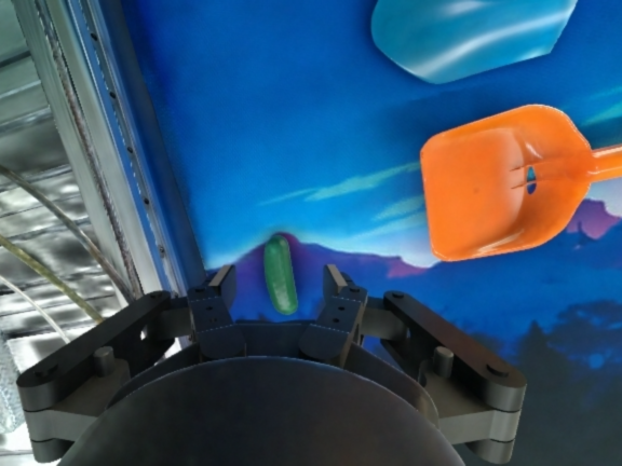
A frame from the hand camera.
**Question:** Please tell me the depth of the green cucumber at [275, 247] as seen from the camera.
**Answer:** That's 22.5 cm.

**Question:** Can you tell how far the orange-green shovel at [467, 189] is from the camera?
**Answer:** The depth is 20.6 cm.

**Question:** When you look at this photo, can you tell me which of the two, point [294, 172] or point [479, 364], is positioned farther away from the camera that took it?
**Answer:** Point [294, 172] is the farther one.

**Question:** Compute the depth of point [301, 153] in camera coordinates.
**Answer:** 23.0 cm or so.

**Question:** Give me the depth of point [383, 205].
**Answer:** About 23.7 cm from the camera.

